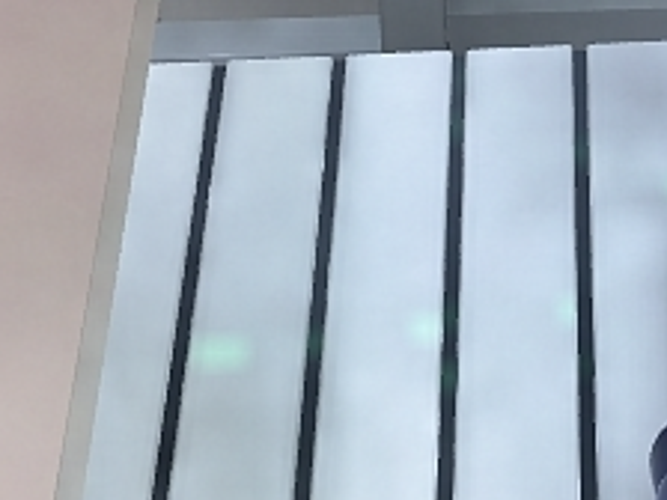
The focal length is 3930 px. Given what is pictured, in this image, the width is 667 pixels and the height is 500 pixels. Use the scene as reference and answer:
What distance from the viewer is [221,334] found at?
2.878 ft

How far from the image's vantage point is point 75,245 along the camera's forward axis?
2.020 ft

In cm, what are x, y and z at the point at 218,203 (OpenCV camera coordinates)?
(-2.7, -1.1, 92.6)

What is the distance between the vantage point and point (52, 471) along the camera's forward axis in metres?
0.56

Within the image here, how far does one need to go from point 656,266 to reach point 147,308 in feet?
0.38

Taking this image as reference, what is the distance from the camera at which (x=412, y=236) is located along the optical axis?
907 mm

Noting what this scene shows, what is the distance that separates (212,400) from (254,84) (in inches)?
5.53

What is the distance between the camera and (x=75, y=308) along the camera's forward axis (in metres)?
0.60

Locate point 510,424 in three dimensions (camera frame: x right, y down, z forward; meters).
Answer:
(0.038, 0.037, 0.838)

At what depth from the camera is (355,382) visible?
0.86 metres

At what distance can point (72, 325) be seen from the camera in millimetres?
596

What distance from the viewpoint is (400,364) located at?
861 millimetres

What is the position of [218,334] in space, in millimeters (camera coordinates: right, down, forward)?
(-26, 19, 877)

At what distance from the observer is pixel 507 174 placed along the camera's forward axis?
92.8cm
